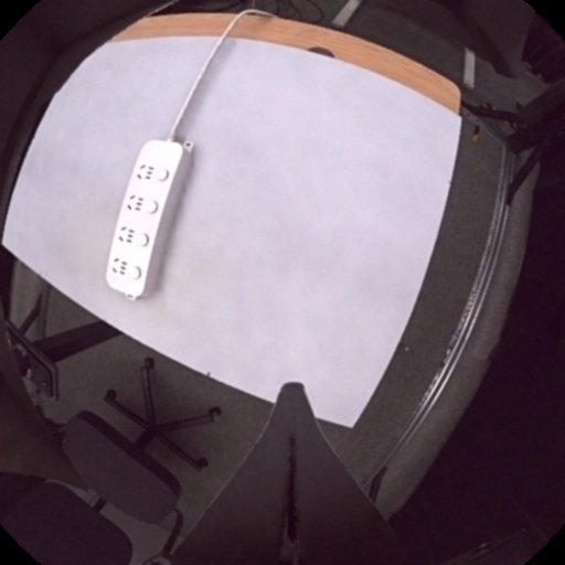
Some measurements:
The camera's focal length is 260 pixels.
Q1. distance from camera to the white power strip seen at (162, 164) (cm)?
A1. 27.2 centimetres

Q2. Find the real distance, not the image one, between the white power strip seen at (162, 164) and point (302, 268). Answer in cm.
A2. 21.9 centimetres

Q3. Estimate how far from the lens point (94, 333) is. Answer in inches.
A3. 21.3 inches

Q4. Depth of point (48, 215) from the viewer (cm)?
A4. 31.7 centimetres

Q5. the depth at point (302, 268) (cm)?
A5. 30.5 centimetres

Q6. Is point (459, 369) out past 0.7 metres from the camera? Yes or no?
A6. yes

